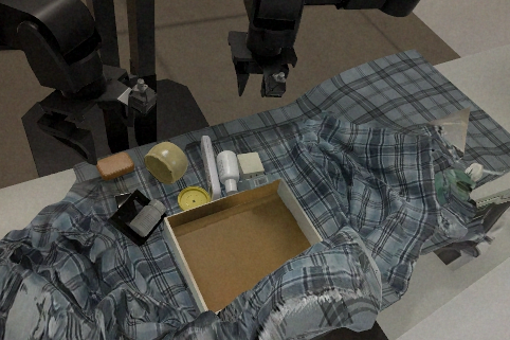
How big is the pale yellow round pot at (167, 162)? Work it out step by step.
Real span: about 7.2 cm
Edges: (152, 148), (180, 176)
Apparent span = sqrt((180 - 152)^2 + (176 - 148)^2) = 40 px
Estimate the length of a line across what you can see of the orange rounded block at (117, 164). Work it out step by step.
Real span: about 6.2 cm
Edges: (98, 172), (131, 160)
Apparent span = sqrt((131 - 98)^2 + (172 - 160)^2) = 35 px
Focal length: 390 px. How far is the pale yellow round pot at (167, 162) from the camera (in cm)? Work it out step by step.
Distance = focal length * real span / apparent span = 390 * 7.2 / 40 = 70.2 cm
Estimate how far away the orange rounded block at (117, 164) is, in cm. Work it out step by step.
Distance = focal length * real span / apparent span = 390 * 6.2 / 35 = 69.1 cm
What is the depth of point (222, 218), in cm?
73.3
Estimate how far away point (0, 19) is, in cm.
43.2
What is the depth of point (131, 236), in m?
0.649
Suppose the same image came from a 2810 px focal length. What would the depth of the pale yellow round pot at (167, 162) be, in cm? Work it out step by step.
Distance = focal length * real span / apparent span = 2810 * 7.2 / 40 = 505.8 cm
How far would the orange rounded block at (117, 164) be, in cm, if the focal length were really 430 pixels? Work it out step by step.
Distance = focal length * real span / apparent span = 430 * 6.2 / 35 = 76.2 cm
